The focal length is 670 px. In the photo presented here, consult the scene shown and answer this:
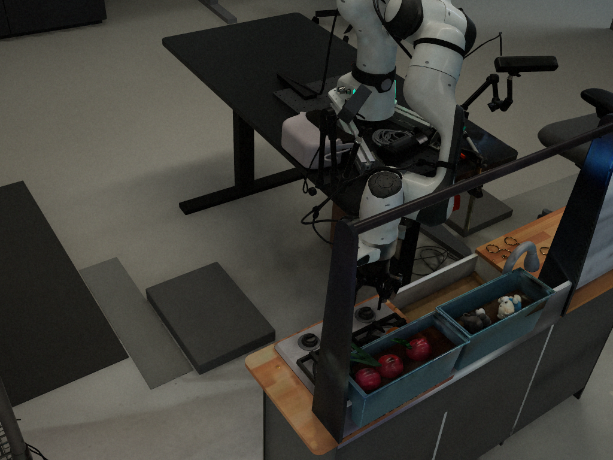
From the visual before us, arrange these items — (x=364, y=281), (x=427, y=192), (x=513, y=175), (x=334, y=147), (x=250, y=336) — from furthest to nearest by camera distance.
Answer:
(x=513, y=175)
(x=250, y=336)
(x=334, y=147)
(x=364, y=281)
(x=427, y=192)

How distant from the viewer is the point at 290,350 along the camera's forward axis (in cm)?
149.3

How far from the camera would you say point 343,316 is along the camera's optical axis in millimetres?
1138

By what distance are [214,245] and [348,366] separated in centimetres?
157.0

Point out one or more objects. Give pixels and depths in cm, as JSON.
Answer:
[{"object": "red radish", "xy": [394, 368], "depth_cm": 127.4}, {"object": "toy radish", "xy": [415, 353], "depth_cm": 131.0}, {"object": "faucet spout", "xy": [534, 260], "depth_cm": 154.6}, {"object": "grey plush toy", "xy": [473, 320], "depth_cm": 138.1}]

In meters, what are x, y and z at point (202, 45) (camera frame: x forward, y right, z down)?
(2.452, -0.378, -0.669)

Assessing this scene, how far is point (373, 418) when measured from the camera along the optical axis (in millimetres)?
1304

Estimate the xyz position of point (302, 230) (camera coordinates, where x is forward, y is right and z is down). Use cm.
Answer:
(279.1, -1.6, 0.4)

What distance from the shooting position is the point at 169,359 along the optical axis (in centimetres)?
222.0

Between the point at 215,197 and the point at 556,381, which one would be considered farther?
the point at 215,197

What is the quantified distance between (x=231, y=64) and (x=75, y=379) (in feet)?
3.83

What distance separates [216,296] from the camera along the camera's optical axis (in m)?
2.39

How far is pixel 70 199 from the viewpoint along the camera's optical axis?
2.89 metres

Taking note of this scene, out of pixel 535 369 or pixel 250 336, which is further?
pixel 250 336

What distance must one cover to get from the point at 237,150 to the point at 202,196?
0.869 ft

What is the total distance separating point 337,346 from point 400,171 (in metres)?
0.43

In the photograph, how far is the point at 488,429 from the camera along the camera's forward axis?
1833 mm

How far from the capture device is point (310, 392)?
1420 millimetres
